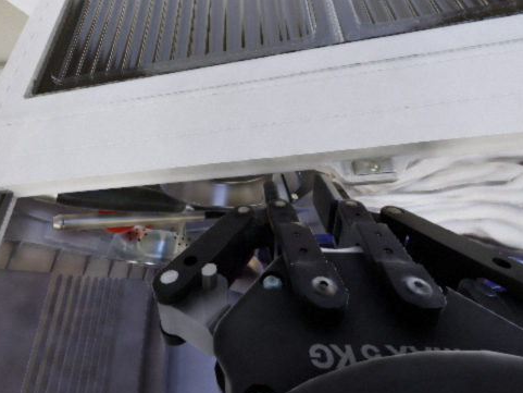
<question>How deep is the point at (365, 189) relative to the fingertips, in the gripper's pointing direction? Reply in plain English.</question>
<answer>For the fingertips to be even with the point at (365, 189), the arm must advance 0.4 in.</answer>
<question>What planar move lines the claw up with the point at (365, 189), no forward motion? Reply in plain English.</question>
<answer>The gripper is lined up with the point at (365, 189) once it moves 2.0 in right and 0.2 in down.</answer>
